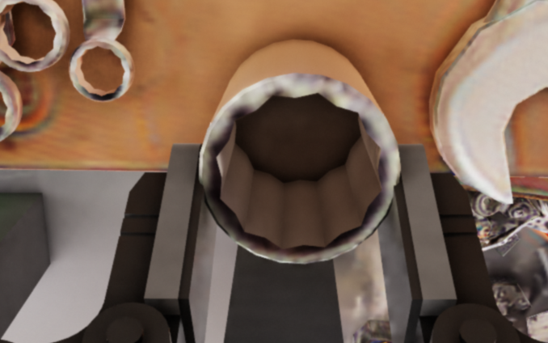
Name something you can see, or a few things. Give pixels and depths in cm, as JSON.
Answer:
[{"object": "wide socket", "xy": [328, 149], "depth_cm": 15.8}]

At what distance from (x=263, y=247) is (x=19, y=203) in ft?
4.031

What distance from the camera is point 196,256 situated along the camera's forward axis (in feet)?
0.385

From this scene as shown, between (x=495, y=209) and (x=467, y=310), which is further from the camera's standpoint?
(x=495, y=209)

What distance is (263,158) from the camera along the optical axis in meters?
0.159

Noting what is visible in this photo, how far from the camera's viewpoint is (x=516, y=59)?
0.152 m

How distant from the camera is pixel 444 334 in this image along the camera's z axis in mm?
103

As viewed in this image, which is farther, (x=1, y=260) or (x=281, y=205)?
(x=1, y=260)

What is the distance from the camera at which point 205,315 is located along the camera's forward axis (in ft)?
0.430

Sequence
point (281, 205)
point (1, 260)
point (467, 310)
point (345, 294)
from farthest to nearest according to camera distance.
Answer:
point (345, 294) > point (1, 260) > point (281, 205) > point (467, 310)

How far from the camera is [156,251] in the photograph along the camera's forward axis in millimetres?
116

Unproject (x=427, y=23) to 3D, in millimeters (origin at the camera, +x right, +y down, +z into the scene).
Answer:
(33, -31, 157)

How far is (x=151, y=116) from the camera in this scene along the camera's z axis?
16.5 centimetres

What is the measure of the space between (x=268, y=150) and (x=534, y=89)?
0.187ft

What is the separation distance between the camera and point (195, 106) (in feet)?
0.539

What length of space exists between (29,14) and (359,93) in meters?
0.078

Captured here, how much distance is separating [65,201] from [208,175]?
1.262 meters

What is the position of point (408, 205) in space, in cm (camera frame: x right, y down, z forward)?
(2.2, 0.6, 12.3)
